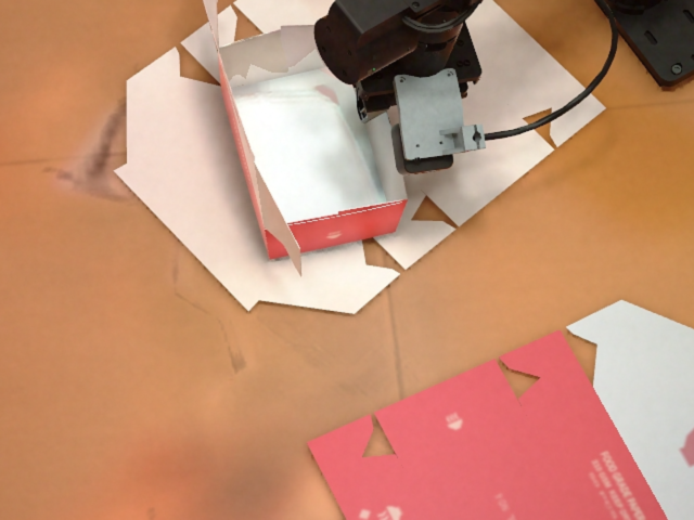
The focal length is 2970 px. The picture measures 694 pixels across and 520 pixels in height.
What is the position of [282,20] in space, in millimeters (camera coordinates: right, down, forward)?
(-56, -207, 2558)

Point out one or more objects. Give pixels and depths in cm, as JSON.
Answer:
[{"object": "open box", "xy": [312, 169], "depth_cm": 249.2}]

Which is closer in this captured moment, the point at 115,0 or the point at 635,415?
the point at 635,415

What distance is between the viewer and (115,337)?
243.4cm

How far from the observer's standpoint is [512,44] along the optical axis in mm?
2550

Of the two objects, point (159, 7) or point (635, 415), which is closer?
point (635, 415)

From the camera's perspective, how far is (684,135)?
2.517 meters

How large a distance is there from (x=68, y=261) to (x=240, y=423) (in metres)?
0.204

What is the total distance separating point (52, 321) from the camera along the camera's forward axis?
2.440 meters

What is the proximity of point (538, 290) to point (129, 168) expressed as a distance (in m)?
0.358

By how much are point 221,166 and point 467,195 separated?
0.683ft

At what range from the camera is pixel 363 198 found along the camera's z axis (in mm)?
2480

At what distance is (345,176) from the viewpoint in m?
2.490

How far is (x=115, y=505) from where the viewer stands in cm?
237.1

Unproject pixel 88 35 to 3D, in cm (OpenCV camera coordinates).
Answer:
(-22.3, -19.4, 255.5)

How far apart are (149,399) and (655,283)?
0.429m

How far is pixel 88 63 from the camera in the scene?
2543 millimetres
